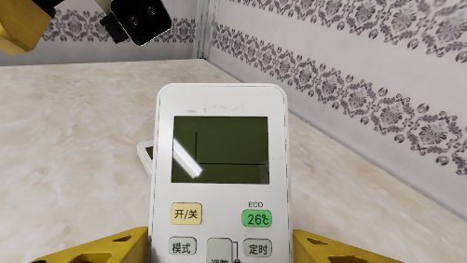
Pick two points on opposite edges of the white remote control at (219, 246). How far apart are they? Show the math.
Real size: about 5.3 cm
Opposite edges: (147, 246), (292, 246)
Size in pixels = 292 - 147 = 145 px
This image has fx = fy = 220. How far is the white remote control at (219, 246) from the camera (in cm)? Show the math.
Distance from the camera = focal length * real size / size in pixels = 220 * 5.3 / 145 = 8.0 cm
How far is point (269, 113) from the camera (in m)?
0.09
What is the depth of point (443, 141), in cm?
32.8
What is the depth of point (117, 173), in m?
0.27
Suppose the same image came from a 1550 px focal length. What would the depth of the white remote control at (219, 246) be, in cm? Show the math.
Distance from the camera = focal length * real size / size in pixels = 1550 * 5.3 / 145 = 56.7 cm
